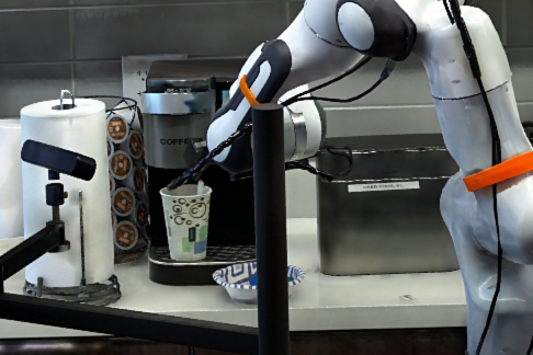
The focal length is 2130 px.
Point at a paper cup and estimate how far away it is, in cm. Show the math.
Pixel: (184, 205)
Edge pixels: (165, 222), (208, 222)
Apparent size = 208 - 165 = 43 px
Real size ≈ 7.1 cm
Depth = focal length × real size / apparent size = 2130 × 7.1 / 43 = 351.7 cm
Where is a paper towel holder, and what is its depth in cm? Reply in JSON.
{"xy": [35, 289], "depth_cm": 349.1}
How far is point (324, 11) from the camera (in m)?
2.98
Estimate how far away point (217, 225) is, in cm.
369.3
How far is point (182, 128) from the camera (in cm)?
354.4
